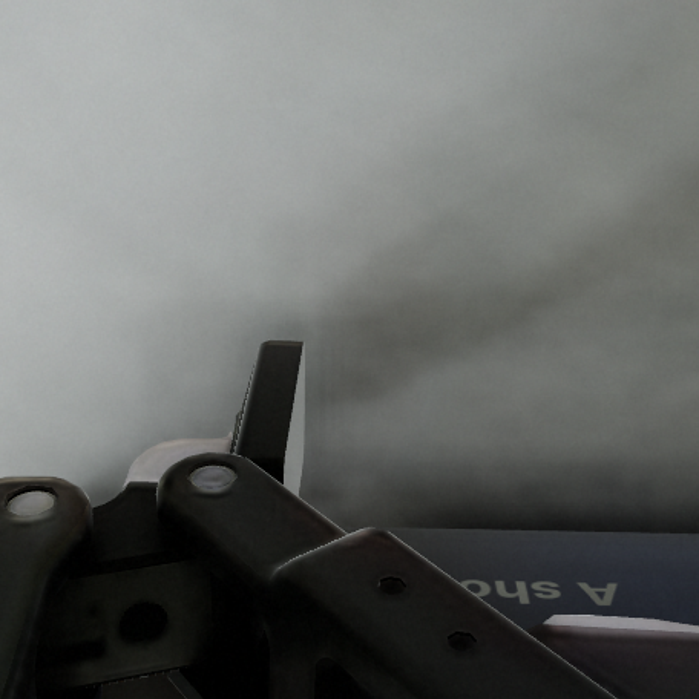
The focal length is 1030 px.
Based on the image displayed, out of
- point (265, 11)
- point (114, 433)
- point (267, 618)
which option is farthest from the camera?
point (114, 433)

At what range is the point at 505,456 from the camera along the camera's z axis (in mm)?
178

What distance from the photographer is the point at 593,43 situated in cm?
15.0

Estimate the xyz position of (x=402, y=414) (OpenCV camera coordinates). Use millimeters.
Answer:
(9, 11, 175)

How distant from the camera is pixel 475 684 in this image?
0.081 m

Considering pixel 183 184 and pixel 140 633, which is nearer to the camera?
pixel 140 633

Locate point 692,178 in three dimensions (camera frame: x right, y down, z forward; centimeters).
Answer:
(5.3, -2.7, 15.8)

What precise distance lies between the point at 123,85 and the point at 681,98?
8.4 centimetres

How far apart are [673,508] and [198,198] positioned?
0.098 metres

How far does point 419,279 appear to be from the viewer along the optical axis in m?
0.165

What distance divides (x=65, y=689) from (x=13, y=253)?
2.97 inches

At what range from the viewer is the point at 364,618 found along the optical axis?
88 mm

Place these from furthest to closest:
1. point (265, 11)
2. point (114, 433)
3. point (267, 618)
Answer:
point (114, 433) > point (265, 11) > point (267, 618)

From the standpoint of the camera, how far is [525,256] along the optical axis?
0.536 feet

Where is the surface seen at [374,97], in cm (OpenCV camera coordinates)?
(0.4, -3.8, 15.3)

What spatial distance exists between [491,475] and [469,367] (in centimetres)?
2.1

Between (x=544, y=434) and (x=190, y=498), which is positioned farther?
(x=544, y=434)

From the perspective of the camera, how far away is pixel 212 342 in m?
0.169

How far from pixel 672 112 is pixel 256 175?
6.4cm

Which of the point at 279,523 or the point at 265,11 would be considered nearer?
the point at 279,523

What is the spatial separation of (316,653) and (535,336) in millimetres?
88

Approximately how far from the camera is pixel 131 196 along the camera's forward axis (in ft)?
0.524

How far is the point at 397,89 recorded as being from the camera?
0.502ft
